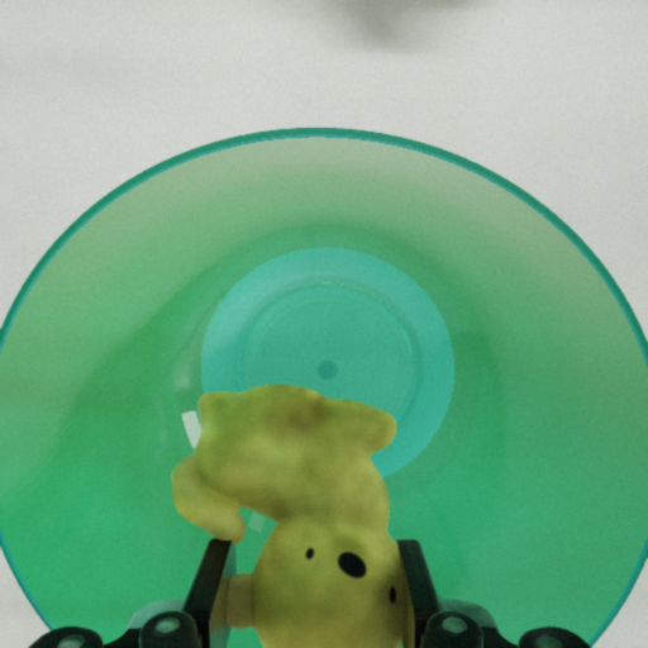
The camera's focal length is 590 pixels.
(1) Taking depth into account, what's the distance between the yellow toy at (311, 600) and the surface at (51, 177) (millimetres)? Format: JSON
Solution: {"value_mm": 156}
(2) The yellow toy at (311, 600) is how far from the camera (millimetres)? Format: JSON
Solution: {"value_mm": 146}
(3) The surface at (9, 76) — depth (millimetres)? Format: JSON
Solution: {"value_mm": 192}
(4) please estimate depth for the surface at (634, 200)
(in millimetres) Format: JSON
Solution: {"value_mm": 195}
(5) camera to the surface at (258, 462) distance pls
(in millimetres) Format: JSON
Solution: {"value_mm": 170}
